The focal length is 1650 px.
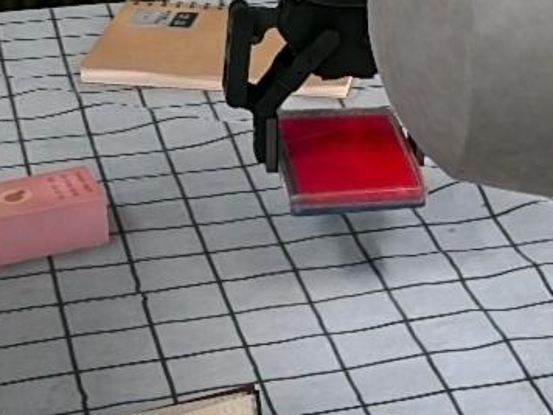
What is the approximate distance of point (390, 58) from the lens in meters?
0.427

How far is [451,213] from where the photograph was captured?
1090mm

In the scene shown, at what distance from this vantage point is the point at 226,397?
84.2 cm

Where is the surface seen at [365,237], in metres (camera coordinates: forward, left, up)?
(1.065, -0.057, -0.019)

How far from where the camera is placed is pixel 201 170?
3.786ft

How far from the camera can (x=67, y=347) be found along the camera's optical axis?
0.955 m

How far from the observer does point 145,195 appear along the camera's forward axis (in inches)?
44.14

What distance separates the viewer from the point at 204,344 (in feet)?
3.125

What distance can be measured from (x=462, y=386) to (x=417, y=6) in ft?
1.704

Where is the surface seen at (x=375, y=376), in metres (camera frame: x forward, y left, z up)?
(0.917, -0.055, -0.094)

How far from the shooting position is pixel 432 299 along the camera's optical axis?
0.990 meters
